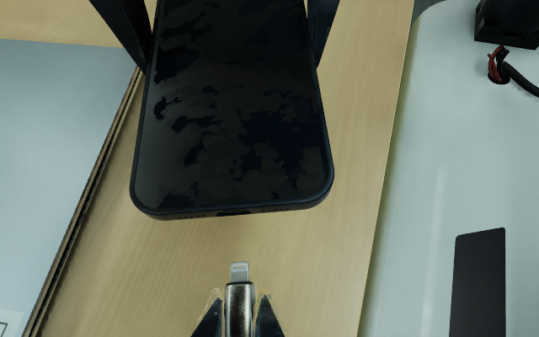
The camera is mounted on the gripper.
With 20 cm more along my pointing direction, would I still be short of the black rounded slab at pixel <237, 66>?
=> nope
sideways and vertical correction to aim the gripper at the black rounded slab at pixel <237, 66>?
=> left by 0.3 cm and up by 7.2 cm
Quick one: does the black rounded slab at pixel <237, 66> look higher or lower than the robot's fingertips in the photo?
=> higher
